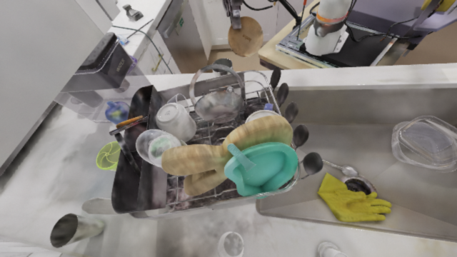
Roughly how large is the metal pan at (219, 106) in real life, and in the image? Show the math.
Actual size ≈ 12.9 cm
Edge pixels: (195, 111), (243, 100)
Apparent size = √((243 − 195)² + (111 − 100)²) = 49 px
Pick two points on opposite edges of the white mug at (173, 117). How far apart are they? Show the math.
Actual size ≈ 11.0 cm
Edge pixels: (159, 110), (196, 130)
Apparent size = √((196 − 159)² + (130 − 110)²) = 42 px
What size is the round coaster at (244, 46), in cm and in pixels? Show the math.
Actual size ≈ 9.8 cm
Edge pixels: (227, 37), (263, 37)
Apparent size = 263 − 227 = 36 px
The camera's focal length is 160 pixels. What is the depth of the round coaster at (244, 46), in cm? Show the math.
Depth = focal length × actual size / apparent size = 160 × 9.8 / 36 = 43.6 cm
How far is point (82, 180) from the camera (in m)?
0.51
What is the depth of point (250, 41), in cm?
43.4
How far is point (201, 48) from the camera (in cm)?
173.2
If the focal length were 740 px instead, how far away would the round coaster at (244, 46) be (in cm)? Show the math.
Depth = focal length × actual size / apparent size = 740 × 9.8 / 36 = 201.4 cm
